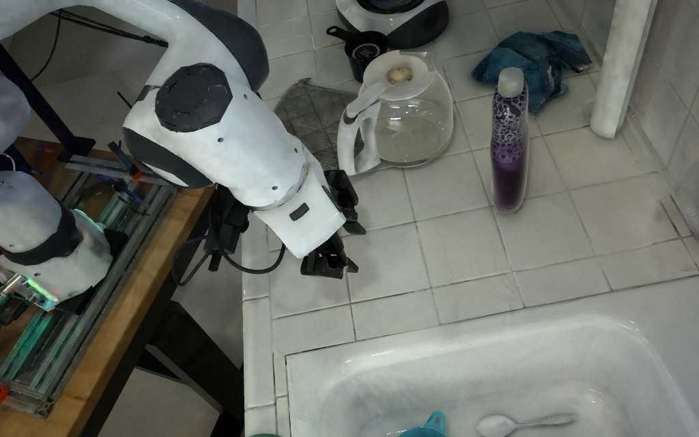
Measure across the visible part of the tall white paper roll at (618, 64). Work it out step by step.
Physical size ≈ 4.6 cm
Edges: (603, 60), (637, 70)
Size in pixels = √((637 − 603)² + (70 − 60)²) = 35 px
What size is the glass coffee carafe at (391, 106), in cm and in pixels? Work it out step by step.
Physical size ≈ 17.0 cm
Edges: (384, 53), (400, 167)
Size in pixels = √((400 − 384)² + (167 − 53)²) = 115 px
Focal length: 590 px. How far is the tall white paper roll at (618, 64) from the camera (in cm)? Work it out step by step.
Distance = focal length × physical size ÷ size in pixels = 590 × 4.6 ÷ 35 = 77.5 cm
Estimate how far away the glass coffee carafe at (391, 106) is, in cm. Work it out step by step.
Distance = focal length × physical size ÷ size in pixels = 590 × 17.0 ÷ 115 = 87.2 cm
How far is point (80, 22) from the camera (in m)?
0.752
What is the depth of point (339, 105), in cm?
101.7
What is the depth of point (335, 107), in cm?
101.6
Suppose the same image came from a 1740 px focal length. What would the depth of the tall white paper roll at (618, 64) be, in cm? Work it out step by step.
Distance = focal length × physical size ÷ size in pixels = 1740 × 4.6 ÷ 35 = 228.7 cm
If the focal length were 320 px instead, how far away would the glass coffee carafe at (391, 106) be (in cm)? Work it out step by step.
Distance = focal length × physical size ÷ size in pixels = 320 × 17.0 ÷ 115 = 47.3 cm
